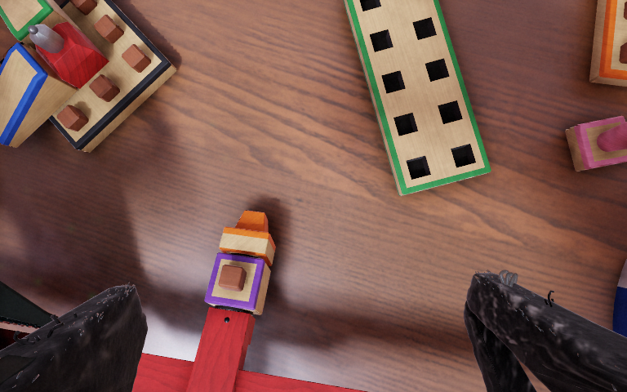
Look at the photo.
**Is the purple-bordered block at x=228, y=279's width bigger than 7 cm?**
nope

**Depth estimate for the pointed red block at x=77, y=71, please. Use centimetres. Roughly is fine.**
26 cm

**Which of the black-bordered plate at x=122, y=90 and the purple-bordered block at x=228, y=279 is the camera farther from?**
the black-bordered plate

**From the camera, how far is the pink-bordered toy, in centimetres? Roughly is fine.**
23 cm

